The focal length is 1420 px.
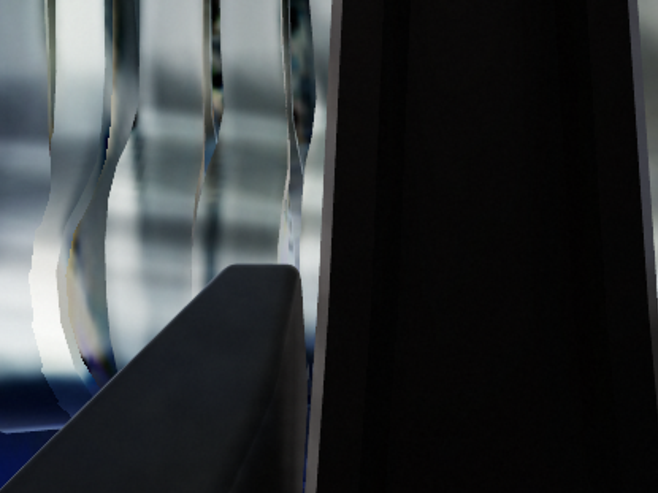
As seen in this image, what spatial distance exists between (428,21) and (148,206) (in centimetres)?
21.2

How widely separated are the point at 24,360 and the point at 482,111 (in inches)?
8.78

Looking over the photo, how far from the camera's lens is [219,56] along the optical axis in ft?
1.13

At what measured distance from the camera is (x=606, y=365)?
7.4cm

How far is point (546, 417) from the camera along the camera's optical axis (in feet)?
0.25

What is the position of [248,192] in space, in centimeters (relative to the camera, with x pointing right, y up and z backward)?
(-1.6, 1.1, -28.0)

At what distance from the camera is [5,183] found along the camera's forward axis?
29.5cm

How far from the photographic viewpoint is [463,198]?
76 mm

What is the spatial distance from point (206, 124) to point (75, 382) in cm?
6.6

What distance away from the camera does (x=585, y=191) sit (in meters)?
0.07

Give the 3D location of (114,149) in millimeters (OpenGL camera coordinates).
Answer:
(-45, 21, -304)

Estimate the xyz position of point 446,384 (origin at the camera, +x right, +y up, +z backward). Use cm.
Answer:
(0.6, -0.7, -7.7)

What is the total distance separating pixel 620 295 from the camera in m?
0.07

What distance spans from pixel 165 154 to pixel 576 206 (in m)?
0.22

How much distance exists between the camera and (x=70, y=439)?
6.3 cm

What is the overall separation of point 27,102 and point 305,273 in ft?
0.25

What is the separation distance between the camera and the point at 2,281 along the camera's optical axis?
283 millimetres
